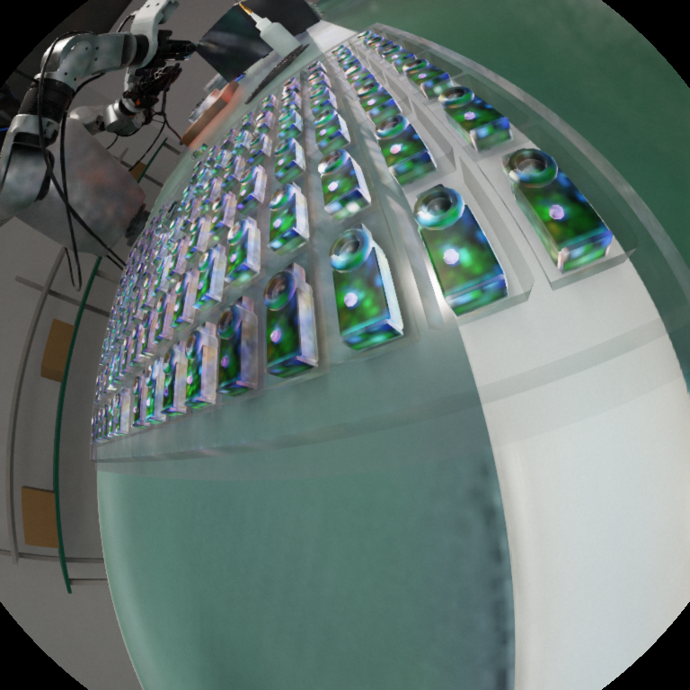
Prompt: Is it more than 6.9 cm from the camera to the clear component tray located at (508, 225)?
Response: No

Prompt: Between the orange-brown square slab located at (217, 103) and the white squeeze bottle located at (272, 39), which is further from where the shot was taken? Reply in plain English.
Response: Of the two, the white squeeze bottle located at (272, 39) and the orange-brown square slab located at (217, 103), the farther is the orange-brown square slab.

Prompt: Not the pixel distance, the real one: how far is the tweezers located at (283, 65) from the white squeeze bottle located at (272, 39)? Reply in plain English.
Response: The direct distance between the tweezers located at (283, 65) and the white squeeze bottle located at (272, 39) works out to 10.3 cm.

Prompt: distance from camera to the spot at pixel (346, 173)? Reply in plain English.
Response: The spot at pixel (346, 173) has a depth from the camera of 8.2 cm.

Prompt: Tell which is farther away: the spot at pixel (356, 260) or the tweezers located at (283, 65). Reply in plain English.
Response: Of the spot at pixel (356, 260) and the tweezers located at (283, 65), the one sitting further away is the tweezers located at (283, 65).

Prompt: Depth ordering question: the spot at pixel (232, 367) in front of the spot at pixel (93, 144) relative to the camera?
Response: Yes

Prompt: what is distance of the spot at pixel (313, 84) to the camera
Reply in plain English.
Response: From the lens, the spot at pixel (313, 84) is about 13.6 cm away.

Prompt: How much extra depth does the spot at pixel (101, 231) have over the spot at pixel (289, 220)? Reply in plain English.
Response: With the spot at pixel (289, 220) set to zero depth, the spot at pixel (101, 231) sits at 28.5 cm.

